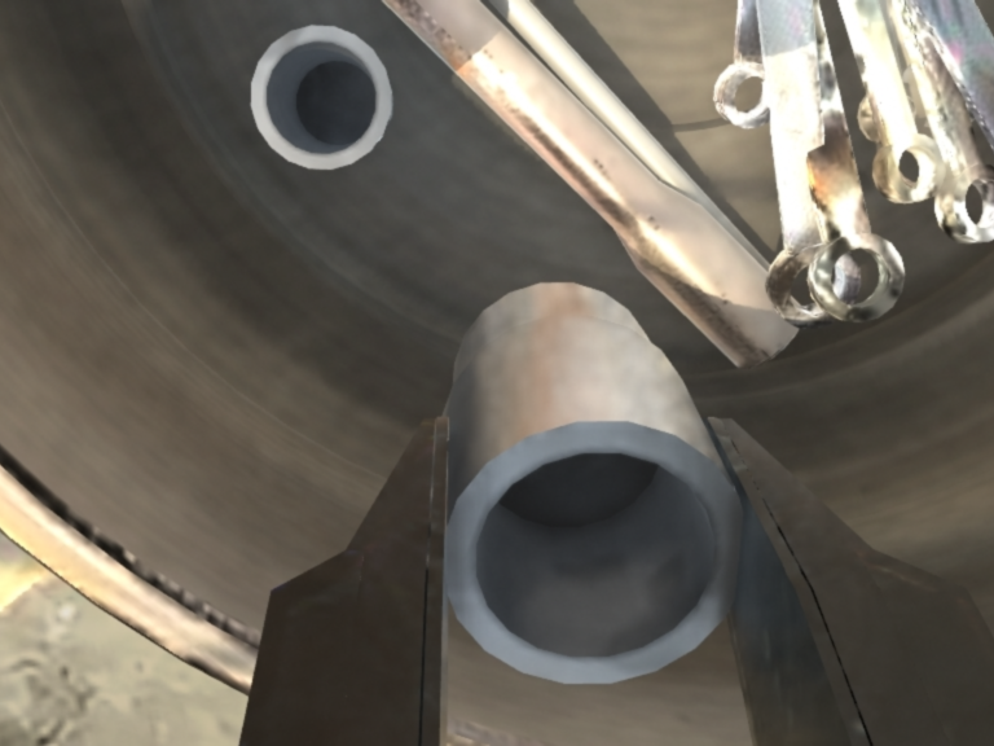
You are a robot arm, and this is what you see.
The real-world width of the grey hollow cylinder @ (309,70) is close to 2.7 centimeters.
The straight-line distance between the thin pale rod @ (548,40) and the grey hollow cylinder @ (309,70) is 5.8 centimeters.
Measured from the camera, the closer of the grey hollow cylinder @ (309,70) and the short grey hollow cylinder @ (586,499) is the short grey hollow cylinder.
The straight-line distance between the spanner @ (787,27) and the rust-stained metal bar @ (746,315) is 7.1 centimeters.
